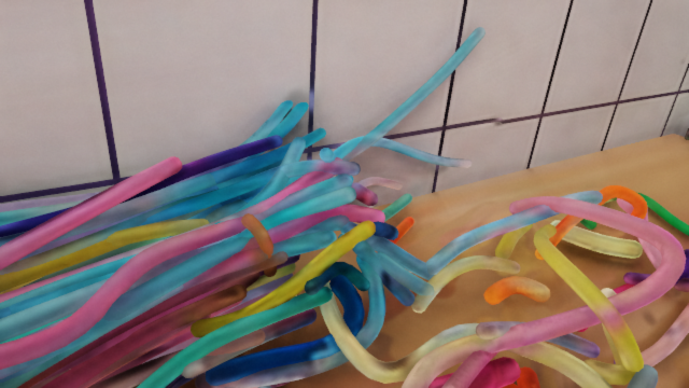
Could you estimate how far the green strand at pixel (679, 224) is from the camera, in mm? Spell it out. Three hundred seventeen millimetres.
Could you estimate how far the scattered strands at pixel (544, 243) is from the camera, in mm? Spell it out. One hundred ninety-seven millimetres.
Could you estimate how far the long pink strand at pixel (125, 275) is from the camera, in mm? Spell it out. One hundred forty-seven millimetres.
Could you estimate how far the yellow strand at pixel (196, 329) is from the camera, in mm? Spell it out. One hundred seventy-six millimetres.
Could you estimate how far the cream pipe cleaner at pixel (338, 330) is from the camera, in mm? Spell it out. One hundred seventy-four millimetres.
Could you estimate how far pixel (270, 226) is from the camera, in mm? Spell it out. One hundred eighty-two millimetres.
